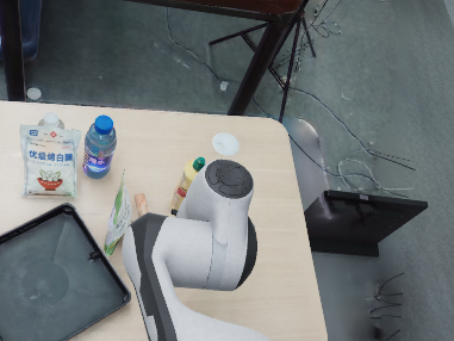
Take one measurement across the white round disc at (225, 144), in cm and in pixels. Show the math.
True size ≈ 7.4 cm
Edge pixels: (215, 134), (234, 153)
Size in the image = √((234 - 215)² + (153 - 134)²) = 27 px
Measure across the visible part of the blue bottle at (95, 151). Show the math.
True size ≈ 6.3 cm
Edge pixels: (84, 149), (113, 154)
Size in the image = √((113 - 84)² + (154 - 149)²) = 29 px
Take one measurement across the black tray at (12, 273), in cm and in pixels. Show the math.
True size ≈ 28.3 cm
Edge pixels: (12, 229), (76, 336)
Size in the image = √((76 - 12)² + (336 - 229)²) = 125 px
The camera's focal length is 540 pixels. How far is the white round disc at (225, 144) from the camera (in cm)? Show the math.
Depth = focal length · true size / size in the image = 540 · 7.4 / 27 = 148.0 cm
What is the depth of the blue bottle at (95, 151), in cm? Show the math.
Depth = focal length · true size / size in the image = 540 · 6.3 / 29 = 117.3 cm
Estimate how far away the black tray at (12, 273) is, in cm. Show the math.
Depth = focal length · true size / size in the image = 540 · 28.3 / 125 = 122.3 cm
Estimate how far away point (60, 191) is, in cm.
127.1
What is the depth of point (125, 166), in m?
1.38
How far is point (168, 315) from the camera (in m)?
0.59
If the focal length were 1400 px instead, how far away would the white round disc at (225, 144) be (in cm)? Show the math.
Depth = focal length · true size / size in the image = 1400 · 7.4 / 27 = 383.7 cm
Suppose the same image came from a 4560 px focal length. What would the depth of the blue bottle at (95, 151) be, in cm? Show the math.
Depth = focal length · true size / size in the image = 4560 · 6.3 / 29 = 990.6 cm
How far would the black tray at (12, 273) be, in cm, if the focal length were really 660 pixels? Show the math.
Depth = focal length · true size / size in the image = 660 · 28.3 / 125 = 149.4 cm
